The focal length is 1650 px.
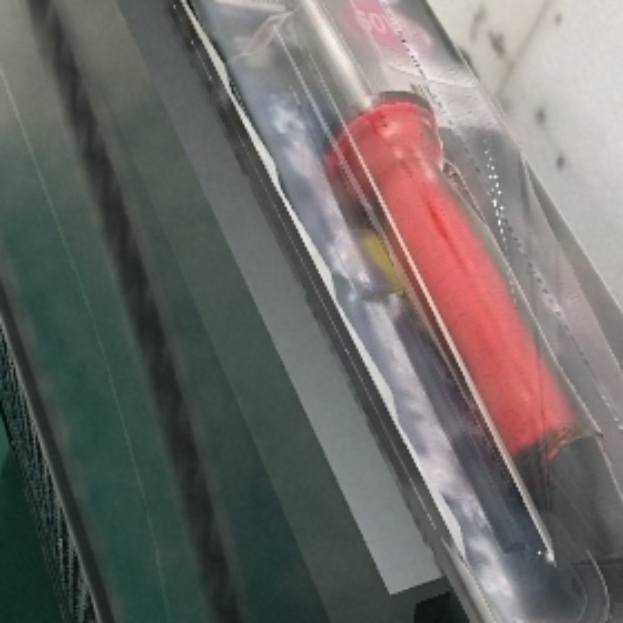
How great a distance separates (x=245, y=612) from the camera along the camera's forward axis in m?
0.080

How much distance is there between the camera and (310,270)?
47 millimetres

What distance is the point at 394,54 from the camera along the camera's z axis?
1.623 ft

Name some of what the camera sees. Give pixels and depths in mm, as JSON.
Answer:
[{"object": "black vented panel", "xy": [163, 366], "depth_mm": 81}]

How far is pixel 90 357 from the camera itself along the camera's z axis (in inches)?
4.90

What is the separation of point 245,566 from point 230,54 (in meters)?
0.394

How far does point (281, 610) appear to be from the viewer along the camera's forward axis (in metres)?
0.069

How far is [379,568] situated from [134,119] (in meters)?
0.024

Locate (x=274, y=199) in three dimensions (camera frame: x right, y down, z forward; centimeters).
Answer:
(-0.1, -0.3, 4.9)

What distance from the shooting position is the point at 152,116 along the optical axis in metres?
0.055

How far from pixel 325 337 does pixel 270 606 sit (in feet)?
0.095

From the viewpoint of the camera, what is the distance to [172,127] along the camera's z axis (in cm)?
5.2

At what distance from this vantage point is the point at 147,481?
0.317 ft

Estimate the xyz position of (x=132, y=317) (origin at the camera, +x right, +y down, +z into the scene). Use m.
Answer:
(-0.009, 0.000, 0.083)
